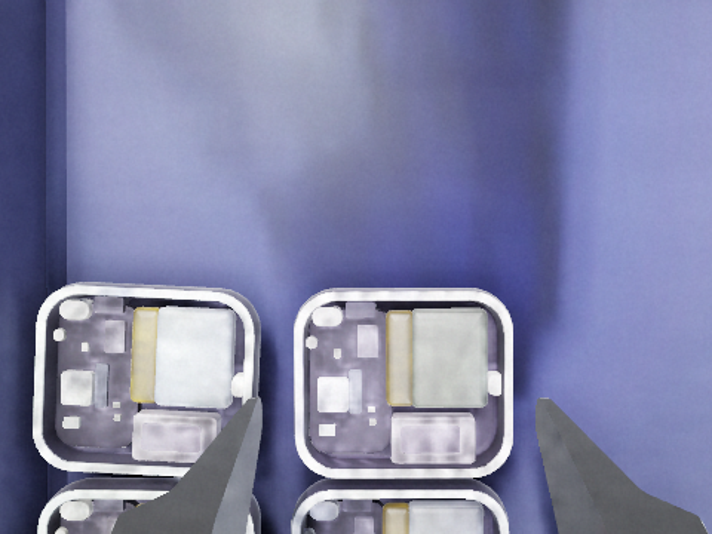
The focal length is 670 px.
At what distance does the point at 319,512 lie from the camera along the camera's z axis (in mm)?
137

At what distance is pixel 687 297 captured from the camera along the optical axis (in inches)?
5.72

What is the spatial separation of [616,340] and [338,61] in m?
0.086

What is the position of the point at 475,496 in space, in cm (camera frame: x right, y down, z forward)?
(2.4, 4.6, 13.3)

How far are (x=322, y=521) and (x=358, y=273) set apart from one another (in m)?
0.052

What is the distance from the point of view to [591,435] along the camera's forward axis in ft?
0.482

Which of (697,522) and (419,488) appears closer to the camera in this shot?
(697,522)

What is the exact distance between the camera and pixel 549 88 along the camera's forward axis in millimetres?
145

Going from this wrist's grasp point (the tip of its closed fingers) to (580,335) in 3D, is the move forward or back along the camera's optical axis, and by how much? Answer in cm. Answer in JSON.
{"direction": "forward", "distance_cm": 2.7}

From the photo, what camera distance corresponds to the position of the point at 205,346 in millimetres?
136

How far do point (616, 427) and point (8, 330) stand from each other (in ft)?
0.422

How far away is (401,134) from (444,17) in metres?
0.027

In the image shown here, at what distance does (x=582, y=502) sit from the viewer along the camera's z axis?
9.1 cm

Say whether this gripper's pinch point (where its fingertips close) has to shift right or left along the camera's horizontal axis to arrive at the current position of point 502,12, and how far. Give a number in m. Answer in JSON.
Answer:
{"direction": "right", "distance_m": 0.024}

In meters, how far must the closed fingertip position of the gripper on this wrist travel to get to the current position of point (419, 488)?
0.025

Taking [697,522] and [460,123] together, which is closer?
[697,522]

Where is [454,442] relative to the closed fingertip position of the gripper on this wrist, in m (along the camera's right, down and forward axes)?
(0.012, 0.011, 0.015)

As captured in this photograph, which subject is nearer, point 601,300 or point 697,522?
point 697,522

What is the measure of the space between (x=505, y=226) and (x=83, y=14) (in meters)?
0.103

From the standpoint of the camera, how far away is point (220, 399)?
0.446ft

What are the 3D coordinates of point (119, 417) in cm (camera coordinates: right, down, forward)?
(-4.8, 3.1, 13.9)

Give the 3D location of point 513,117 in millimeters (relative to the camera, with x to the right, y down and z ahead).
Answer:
(35, -33, 146)

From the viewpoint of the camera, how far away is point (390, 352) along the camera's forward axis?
13.5 centimetres

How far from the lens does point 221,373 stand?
136 millimetres
